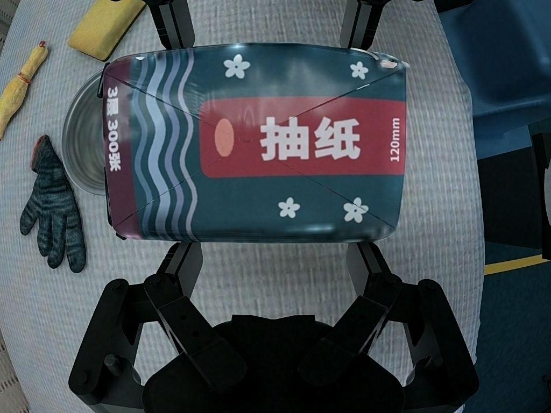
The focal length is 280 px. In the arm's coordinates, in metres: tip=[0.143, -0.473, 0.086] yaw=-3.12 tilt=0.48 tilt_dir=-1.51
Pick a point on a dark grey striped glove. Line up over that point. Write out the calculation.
Dark grey striped glove: pixel (53, 180)
Spot straight below the gripper: (276, 229)
Gap right in the image ≈ -0.262 m
Gap up in the image ≈ 0.051 m
Image right, in the arm's axes = (cos(yaw), sin(yaw)) = (cos(-3.12), sin(-3.12)) = (-1.000, -0.022)
Image up, in the arm's axes = (-sin(yaw), cos(yaw)) = (0.022, -1.000)
Move = gap right * image right + gap up * image up = -0.262 * (-1.000, -0.022) + 0.051 * (0.022, -1.000) = (0.263, -0.045) m
Goal = tip + move = (0.143, -0.473) + (0.263, -0.045) = (0.406, -0.518) m
Length of the move = sqrt(0.263^2 + (-0.045)^2) = 0.267 m
Lined up before moving (within 0.02 m)? 0.267 >= 0.02, so no
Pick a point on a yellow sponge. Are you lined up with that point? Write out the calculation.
Yellow sponge: pixel (92, 39)
Spot straight below the gripper: (276, 229)
Gap right in the image ≈ -0.216 m
Gap up in the image ≈ 0.217 m
Image right, in the arm's axes = (cos(yaw), sin(yaw)) = (cos(-3.12), sin(-3.12)) = (-1.000, -0.022)
Image up, in the arm's axes = (-sin(yaw), cos(yaw)) = (0.022, -1.000)
Move = gap right * image right + gap up * image up = -0.216 * (-1.000, -0.022) + 0.217 * (0.022, -1.000) = (0.221, -0.212) m
Goal = tip + move = (0.143, -0.473) + (0.221, -0.212) = (0.364, -0.685) m
Length of the move = sqrt(0.221^2 + (-0.212)^2) = 0.306 m
Lined up (within 0.02 m)? 0.306 >= 0.02, so no
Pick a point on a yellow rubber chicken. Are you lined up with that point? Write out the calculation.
Yellow rubber chicken: pixel (9, 98)
Spot straight below the gripper: (276, 229)
Gap right in the image ≈ -0.369 m
Gap up in the image ≈ 0.170 m
Image right, in the arm's axes = (cos(yaw), sin(yaw)) = (cos(-3.12), sin(-3.12)) = (-1.000, -0.022)
Image up, in the arm's axes = (-sin(yaw), cos(yaw)) = (0.022, -1.000)
Move = gap right * image right + gap up * image up = -0.369 * (-1.000, -0.022) + 0.170 * (0.022, -1.000) = (0.373, -0.162) m
Goal = tip + move = (0.143, -0.473) + (0.373, -0.162) = (0.516, -0.635) m
Length of the move = sqrt(0.373^2 + (-0.162)^2) = 0.407 m
Lined up (within 0.02 m)? 0.407 >= 0.02, so no
